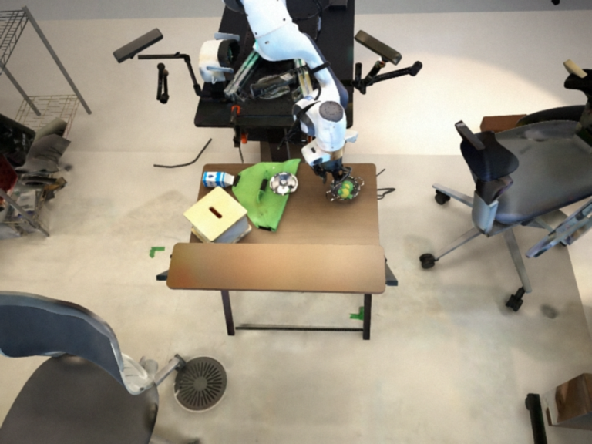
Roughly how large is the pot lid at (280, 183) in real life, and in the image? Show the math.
Physical size: about 9.7 cm
Edges: (269, 183), (297, 183)
Size in the image = 297 - 269 = 28 px
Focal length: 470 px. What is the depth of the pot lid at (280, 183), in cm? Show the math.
Depth = focal length * physical size / size in the image = 470 * 9.7 / 28 = 162.8 cm
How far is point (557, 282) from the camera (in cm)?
215.0
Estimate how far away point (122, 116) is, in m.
2.911
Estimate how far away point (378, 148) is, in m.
2.635
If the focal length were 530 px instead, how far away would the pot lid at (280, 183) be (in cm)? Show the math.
Depth = focal length * physical size / size in the image = 530 * 9.7 / 28 = 183.6 cm
